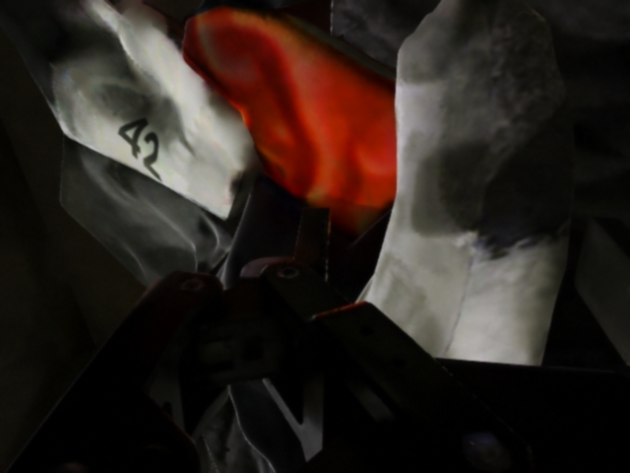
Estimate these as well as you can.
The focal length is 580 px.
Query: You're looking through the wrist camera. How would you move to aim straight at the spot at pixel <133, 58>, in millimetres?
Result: 133 left, 30 up
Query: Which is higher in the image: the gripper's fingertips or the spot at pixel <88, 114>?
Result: the spot at pixel <88, 114>
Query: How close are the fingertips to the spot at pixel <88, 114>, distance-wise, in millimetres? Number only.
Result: 198
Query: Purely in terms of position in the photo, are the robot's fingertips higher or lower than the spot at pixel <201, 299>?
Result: higher
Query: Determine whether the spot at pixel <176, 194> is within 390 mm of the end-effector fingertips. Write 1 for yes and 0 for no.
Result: 1
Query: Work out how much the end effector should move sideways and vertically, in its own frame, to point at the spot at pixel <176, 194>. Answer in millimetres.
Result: 122 left, 42 down
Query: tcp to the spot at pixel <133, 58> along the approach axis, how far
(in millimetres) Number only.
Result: 129
